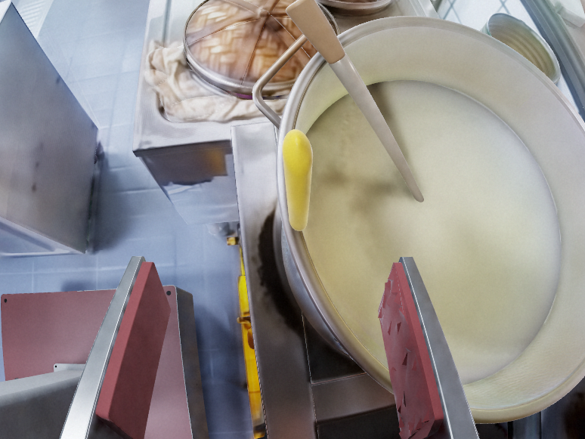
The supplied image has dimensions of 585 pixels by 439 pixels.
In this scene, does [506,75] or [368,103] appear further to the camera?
[506,75]

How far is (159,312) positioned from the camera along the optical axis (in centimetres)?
8.9

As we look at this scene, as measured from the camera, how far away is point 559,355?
0.248 metres

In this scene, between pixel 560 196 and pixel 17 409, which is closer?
pixel 560 196

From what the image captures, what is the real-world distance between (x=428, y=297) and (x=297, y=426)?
37.7 centimetres

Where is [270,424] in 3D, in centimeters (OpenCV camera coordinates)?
(-2.5, 24.3, 37.4)

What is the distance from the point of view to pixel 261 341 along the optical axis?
1.318ft

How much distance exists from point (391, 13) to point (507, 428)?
2.726 feet

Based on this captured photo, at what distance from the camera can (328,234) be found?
12.33 inches

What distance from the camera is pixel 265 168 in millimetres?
464

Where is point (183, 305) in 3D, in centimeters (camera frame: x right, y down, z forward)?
(-30.1, 23.7, 92.9)

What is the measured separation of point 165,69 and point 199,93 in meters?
0.087

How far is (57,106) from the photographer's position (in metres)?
0.868

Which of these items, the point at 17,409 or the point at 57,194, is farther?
the point at 57,194

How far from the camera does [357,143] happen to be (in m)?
0.342

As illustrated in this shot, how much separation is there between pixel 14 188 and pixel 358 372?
0.836 metres

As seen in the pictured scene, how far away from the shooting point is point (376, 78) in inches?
14.22
